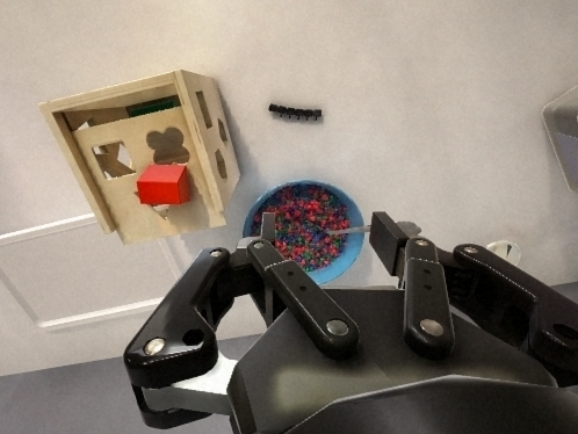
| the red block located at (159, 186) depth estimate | 10 in |
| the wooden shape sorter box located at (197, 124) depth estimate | 10 in |
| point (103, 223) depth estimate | 12 in |
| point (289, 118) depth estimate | 15 in |
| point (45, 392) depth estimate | 21 in |
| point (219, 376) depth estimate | 3 in |
